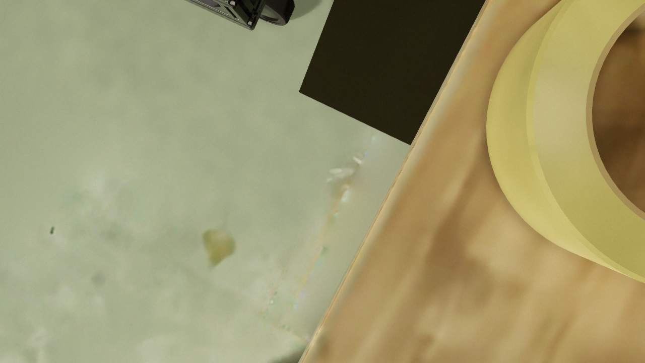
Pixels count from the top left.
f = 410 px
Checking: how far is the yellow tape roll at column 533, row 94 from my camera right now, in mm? The camera is separated from the yellow tape roll at column 533, row 94 by 128 millimeters.
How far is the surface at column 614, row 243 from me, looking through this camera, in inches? The z-distance from the camera to the surface at column 614, row 243 is 5.0 inches.
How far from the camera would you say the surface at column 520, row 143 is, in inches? The z-distance from the camera to the surface at column 520, row 143 is 5.4 inches.
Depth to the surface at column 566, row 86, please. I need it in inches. The surface at column 566, row 86 has a depth from the camera of 5.0 inches.
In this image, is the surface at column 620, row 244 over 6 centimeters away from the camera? Yes
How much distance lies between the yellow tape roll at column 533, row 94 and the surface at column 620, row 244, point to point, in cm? The Euclidean distance from the yellow tape roll at column 533, row 94 to the surface at column 620, row 244 measures 5.3 centimeters.
